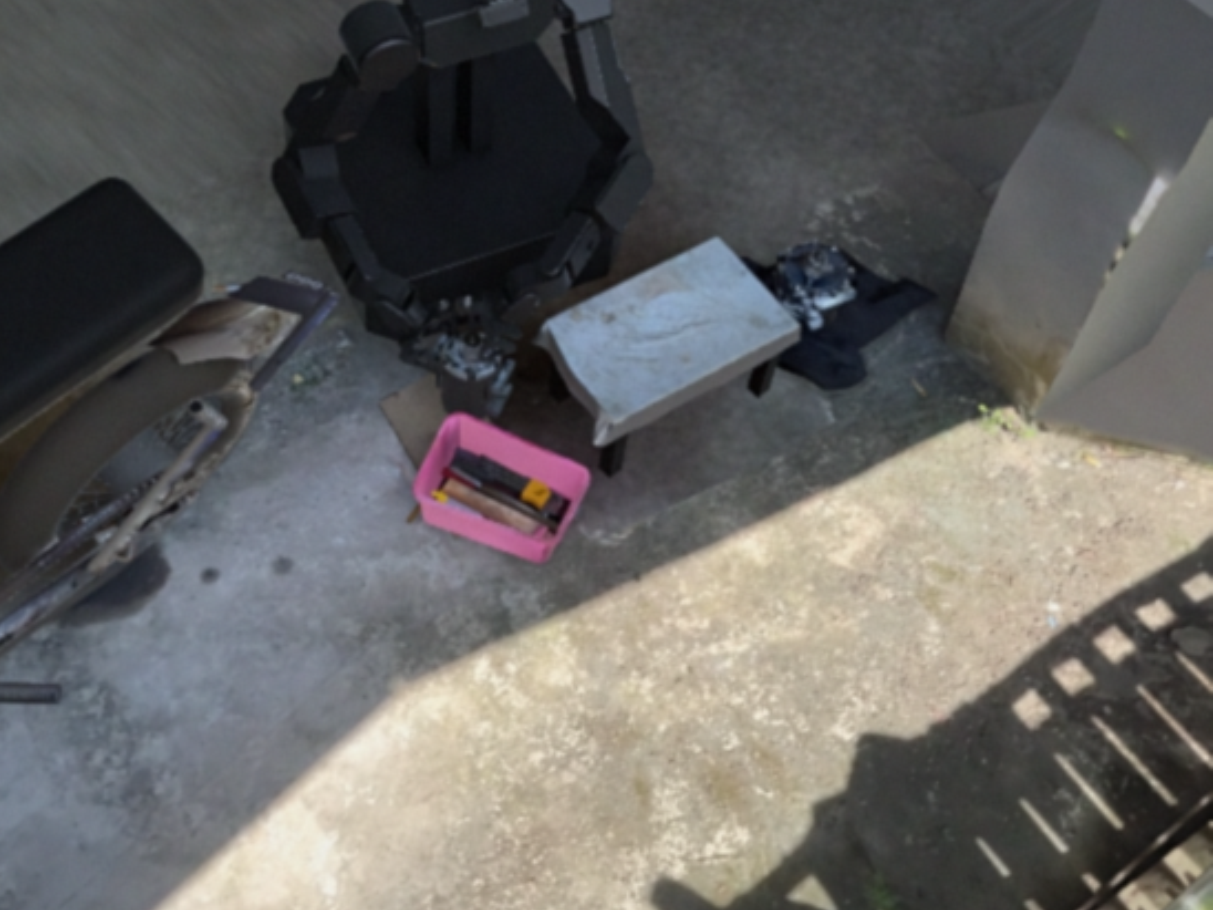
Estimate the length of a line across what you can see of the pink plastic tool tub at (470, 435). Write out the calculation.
Actual span ≈ 30.8 cm
Edges: (425, 458), (568, 522)
Apparent span = √((568 − 425)² + (522 − 458)²) = 157 px
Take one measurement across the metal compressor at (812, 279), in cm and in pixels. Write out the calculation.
Actual span ≈ 16.3 cm
Edges: (790, 250), (836, 312)
Apparent span = √((836 − 790)² + (312 − 250)²) = 77 px
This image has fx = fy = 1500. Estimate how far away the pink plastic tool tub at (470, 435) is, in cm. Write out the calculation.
Distance = focal length × actual span ÷ apparent span = 1500 × 30.8 ÷ 157 = 294.3 cm
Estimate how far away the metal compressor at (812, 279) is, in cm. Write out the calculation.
Distance = focal length × actual span ÷ apparent span = 1500 × 16.3 ÷ 77 = 317.5 cm
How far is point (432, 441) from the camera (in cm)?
308.0
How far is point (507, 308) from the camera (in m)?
2.826
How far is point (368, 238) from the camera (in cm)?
307.0
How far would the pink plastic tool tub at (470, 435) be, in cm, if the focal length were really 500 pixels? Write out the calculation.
Distance = focal length × actual span ÷ apparent span = 500 × 30.8 ÷ 157 = 98.1 cm
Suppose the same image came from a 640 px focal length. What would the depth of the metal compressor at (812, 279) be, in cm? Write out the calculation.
Distance = focal length × actual span ÷ apparent span = 640 × 16.3 ÷ 77 = 135.5 cm
